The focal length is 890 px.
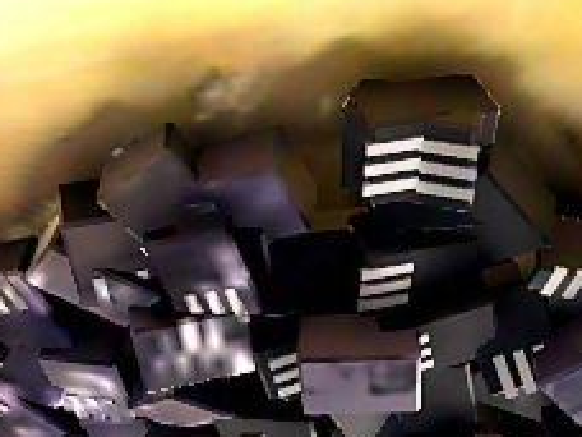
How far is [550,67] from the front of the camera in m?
0.11

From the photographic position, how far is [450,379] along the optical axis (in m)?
0.13

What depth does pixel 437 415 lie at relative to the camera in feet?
0.45

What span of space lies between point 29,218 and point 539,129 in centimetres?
7.4

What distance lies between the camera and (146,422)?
150mm

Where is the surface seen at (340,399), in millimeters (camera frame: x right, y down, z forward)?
(7, 26, 125)

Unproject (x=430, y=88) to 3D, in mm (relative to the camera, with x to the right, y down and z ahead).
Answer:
(17, -16, 112)

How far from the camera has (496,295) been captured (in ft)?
0.41

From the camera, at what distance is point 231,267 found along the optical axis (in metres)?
0.12

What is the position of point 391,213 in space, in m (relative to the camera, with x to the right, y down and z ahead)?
(0.013, -0.001, 0.118)

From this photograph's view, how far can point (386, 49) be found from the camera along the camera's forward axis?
0.370 feet

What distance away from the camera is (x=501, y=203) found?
11.4 centimetres

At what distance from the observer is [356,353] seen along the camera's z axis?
12.0 centimetres
